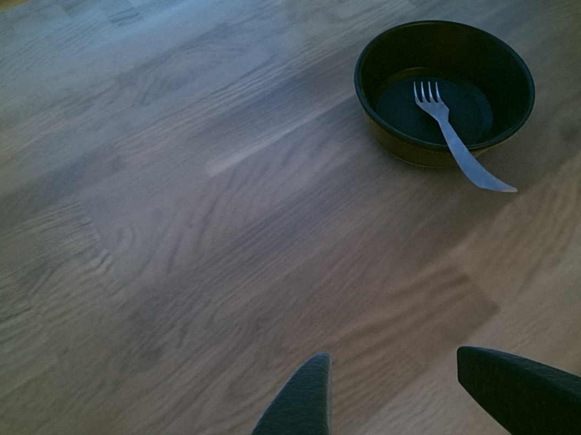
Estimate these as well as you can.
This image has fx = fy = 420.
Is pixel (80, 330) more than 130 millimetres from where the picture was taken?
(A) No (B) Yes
B
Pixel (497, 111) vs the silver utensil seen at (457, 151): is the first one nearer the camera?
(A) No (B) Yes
A
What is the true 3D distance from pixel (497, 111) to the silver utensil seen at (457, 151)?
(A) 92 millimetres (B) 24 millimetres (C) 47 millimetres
A
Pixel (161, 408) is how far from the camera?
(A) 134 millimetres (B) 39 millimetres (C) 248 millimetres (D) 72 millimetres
C
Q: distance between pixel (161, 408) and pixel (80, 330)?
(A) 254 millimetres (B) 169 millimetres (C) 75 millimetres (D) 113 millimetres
C
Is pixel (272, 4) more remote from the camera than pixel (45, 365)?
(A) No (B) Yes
B
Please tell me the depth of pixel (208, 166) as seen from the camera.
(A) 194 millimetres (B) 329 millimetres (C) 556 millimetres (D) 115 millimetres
B
